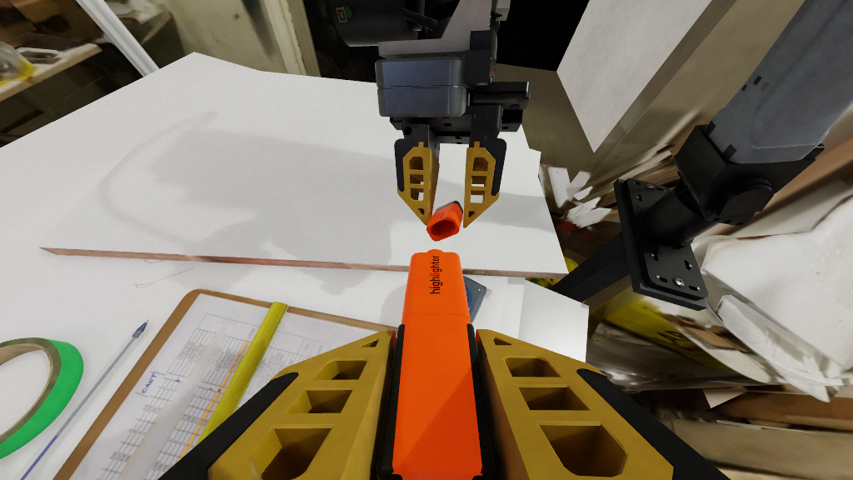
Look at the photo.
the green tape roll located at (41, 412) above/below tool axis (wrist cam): Down by 13.4 cm.
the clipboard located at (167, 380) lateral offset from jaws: Left by 23.6 cm.
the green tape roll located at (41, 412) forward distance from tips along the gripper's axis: 4.8 cm.
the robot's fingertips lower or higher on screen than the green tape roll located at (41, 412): Higher.
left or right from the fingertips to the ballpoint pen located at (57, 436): Left.
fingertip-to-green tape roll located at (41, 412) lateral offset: Left by 30.6 cm.
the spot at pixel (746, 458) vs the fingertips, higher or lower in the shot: Lower.
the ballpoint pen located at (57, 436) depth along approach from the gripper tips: 4.1 cm.
